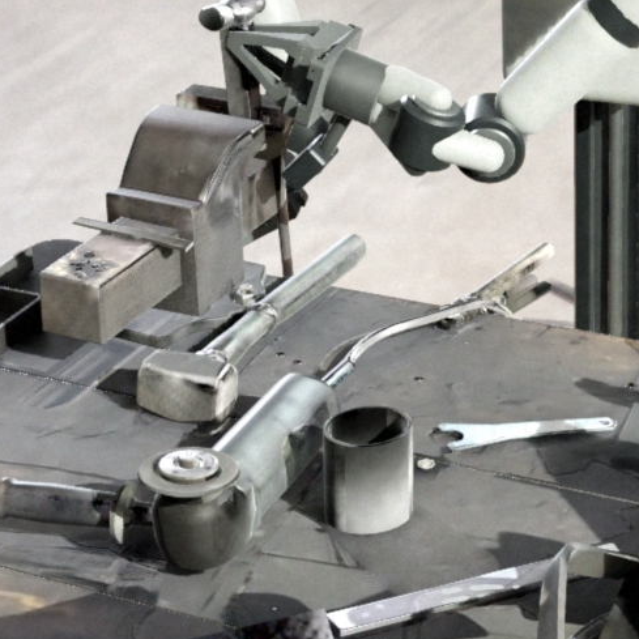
**Let me know the depth of the spot at pixel (107, 451).**
177 cm

**Let me know the depth of the small silver hammer at (248, 99).**
199 cm

**Let me know the depth of the spot at pixel (475, 346).**
191 cm

